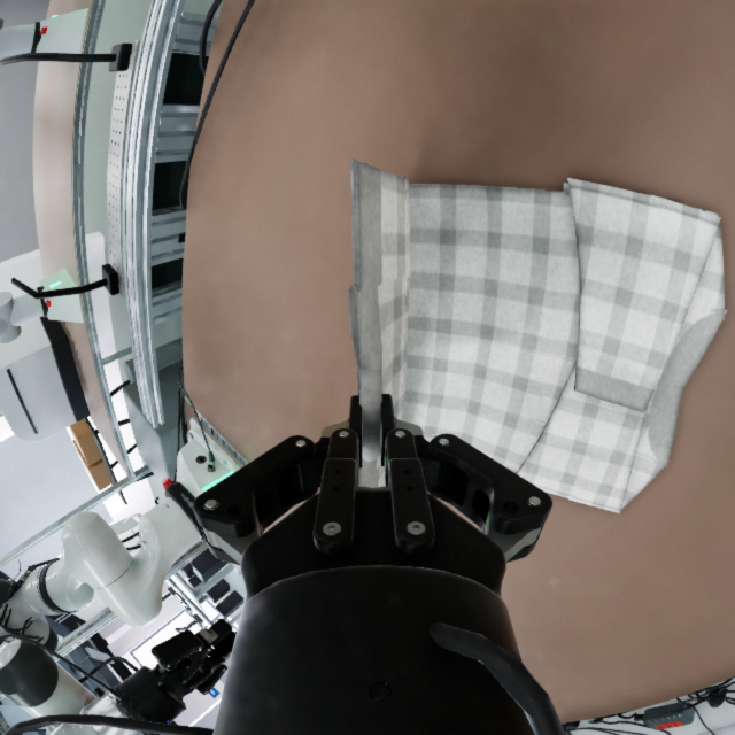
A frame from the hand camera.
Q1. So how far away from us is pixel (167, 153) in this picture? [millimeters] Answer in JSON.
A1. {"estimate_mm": 584}

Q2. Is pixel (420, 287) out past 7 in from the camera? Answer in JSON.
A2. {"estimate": true}

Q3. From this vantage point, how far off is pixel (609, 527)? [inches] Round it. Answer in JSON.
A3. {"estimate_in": 12}

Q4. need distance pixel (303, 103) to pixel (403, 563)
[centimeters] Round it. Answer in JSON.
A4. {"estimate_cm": 42}

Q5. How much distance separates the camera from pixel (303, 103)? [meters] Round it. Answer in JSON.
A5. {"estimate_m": 0.32}

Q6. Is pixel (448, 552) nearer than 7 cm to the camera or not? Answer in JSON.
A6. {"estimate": false}

